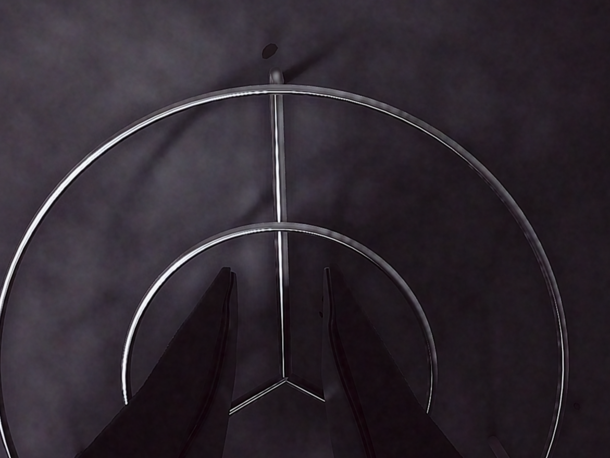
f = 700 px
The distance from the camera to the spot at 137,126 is 4.9 inches.
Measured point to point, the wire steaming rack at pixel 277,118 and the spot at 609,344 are 3.9 inches apart.
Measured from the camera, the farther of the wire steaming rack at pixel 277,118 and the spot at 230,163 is the spot at 230,163.
